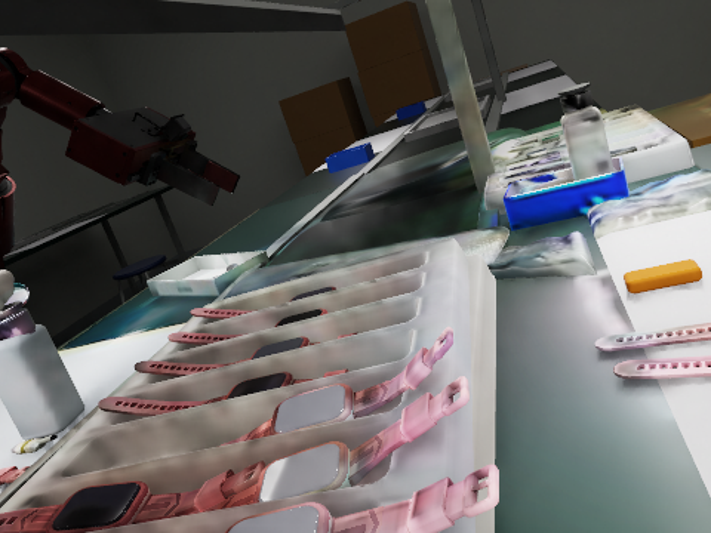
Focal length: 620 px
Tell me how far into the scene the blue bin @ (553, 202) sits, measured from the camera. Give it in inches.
It's roughly 30.5 in from the lens.
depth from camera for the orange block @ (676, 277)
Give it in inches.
Around 19.9 in.
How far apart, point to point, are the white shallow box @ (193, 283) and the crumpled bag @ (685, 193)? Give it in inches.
Roughly 28.2 in.
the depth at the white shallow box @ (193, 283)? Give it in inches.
It's about 40.1 in away.
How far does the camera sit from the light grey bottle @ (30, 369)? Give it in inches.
It's 24.6 in away.
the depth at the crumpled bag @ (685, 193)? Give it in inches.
Close to 26.9 in.
